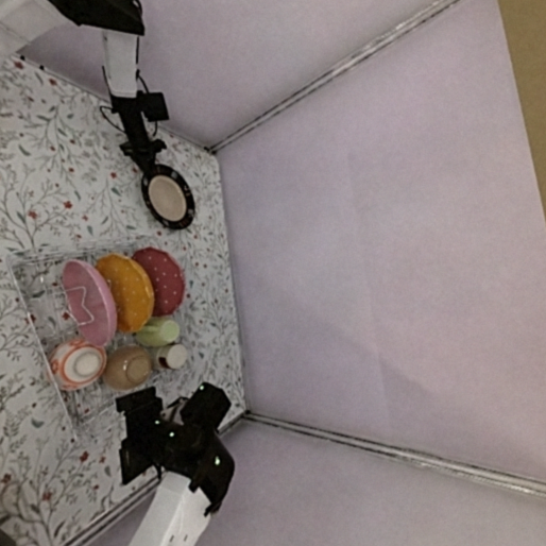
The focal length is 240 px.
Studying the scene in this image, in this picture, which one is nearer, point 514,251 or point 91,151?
point 514,251

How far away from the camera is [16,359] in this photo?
19.06 inches

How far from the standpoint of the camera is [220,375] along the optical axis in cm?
92.9

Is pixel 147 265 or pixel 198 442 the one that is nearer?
pixel 198 442

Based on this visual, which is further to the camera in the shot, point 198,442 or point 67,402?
point 67,402

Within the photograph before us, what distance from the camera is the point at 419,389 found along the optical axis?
0.726m

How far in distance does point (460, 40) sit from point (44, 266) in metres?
1.172

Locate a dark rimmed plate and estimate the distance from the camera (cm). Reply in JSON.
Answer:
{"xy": [174, 210], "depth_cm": 84.8}

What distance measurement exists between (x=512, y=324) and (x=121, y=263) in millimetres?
949

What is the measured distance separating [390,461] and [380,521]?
0.649 feet

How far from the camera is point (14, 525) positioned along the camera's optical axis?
455mm

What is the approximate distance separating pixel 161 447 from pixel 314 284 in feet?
2.134

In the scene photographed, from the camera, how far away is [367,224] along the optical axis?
78.2 centimetres

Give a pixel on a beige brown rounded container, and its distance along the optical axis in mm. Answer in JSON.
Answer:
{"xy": [134, 360], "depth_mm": 590}

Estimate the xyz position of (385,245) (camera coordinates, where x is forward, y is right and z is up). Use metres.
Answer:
(0.757, 0.334, 0.083)

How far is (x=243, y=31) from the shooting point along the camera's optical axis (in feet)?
2.090

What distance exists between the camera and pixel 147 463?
0.418 meters

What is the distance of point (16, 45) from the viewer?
0.375 meters

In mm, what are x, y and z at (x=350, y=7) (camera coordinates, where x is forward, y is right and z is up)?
(628, 195, 690)
